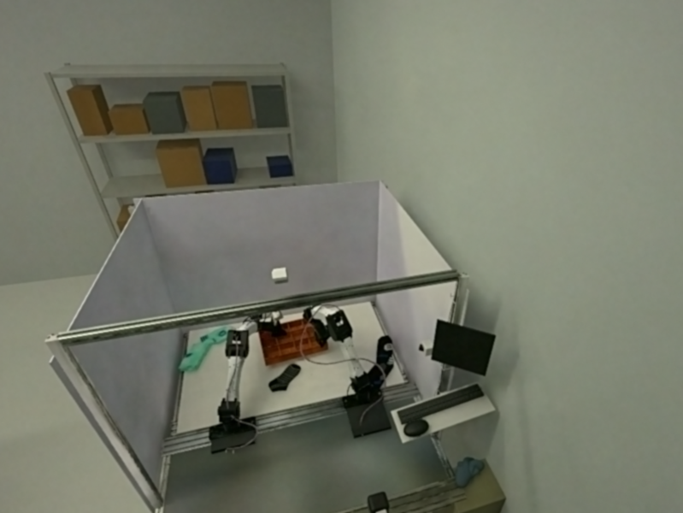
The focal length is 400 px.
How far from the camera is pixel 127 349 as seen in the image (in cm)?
161.6

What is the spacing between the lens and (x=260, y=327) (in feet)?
6.99

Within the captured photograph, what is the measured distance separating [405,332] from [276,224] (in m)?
0.91

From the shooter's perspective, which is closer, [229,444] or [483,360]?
[483,360]

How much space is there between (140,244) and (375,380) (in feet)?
4.24

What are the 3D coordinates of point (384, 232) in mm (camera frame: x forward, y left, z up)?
(2227, -242, 136)

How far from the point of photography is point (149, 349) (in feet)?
6.04

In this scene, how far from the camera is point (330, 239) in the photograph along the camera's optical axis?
7.605 ft

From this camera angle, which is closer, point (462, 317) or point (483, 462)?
point (462, 317)

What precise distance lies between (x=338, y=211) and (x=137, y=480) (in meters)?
1.48

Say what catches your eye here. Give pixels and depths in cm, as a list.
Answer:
- keyboard (439,405): 149.8 cm

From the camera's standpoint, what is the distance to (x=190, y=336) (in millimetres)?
2396

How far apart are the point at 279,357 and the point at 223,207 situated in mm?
833

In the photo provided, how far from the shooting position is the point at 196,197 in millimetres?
2056

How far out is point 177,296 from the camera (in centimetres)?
232.0

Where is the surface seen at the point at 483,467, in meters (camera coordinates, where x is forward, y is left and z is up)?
(1.600, -0.609, -0.909)

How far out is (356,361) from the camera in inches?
73.09

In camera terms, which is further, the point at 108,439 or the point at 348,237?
the point at 348,237
